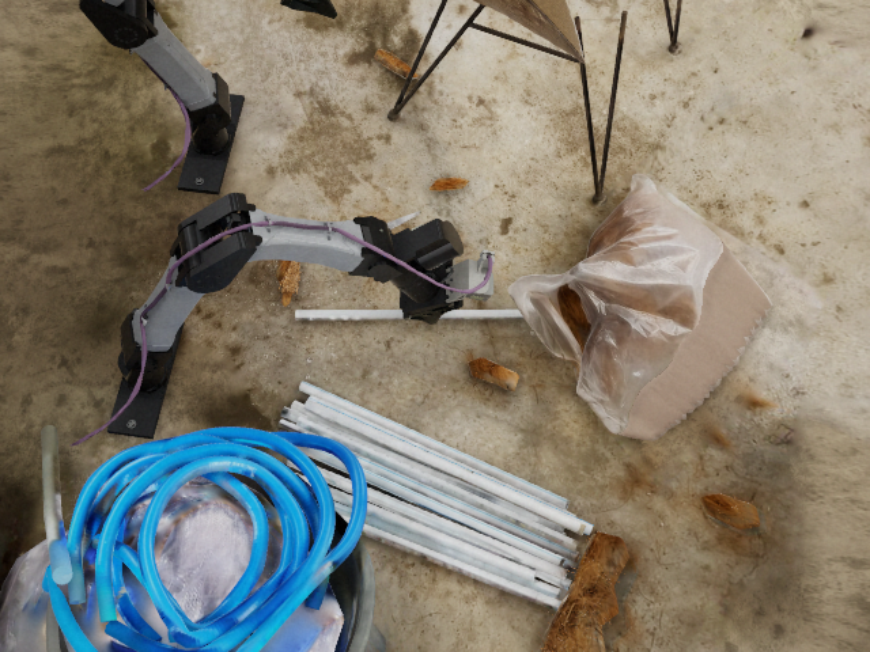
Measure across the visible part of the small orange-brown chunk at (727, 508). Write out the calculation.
Real size ≈ 9.3 cm
Endpoints: (700, 499), (759, 520)
Size in the image = √((759 - 700)² + (520 - 499)²) = 63 px
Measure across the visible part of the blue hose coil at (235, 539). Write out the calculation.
Real size ≈ 38.6 cm
Endpoints: (67, 539), (358, 539)
Size in the image = 358 - 67 = 291 px
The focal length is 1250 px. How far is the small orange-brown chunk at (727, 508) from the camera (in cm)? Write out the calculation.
Depth = focal length × real size / size in the image = 1250 × 9.3 / 63 = 184.5 cm
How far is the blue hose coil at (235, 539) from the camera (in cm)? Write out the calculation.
Depth = focal length × real size / size in the image = 1250 × 38.6 / 291 = 165.8 cm
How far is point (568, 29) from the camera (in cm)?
171.2
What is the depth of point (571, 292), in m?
1.962
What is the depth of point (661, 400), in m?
1.913
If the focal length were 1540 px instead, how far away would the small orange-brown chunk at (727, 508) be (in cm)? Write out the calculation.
Depth = focal length × real size / size in the image = 1540 × 9.3 / 63 = 227.3 cm
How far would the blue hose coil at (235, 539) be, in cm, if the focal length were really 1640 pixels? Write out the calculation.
Depth = focal length × real size / size in the image = 1640 × 38.6 / 291 = 217.5 cm
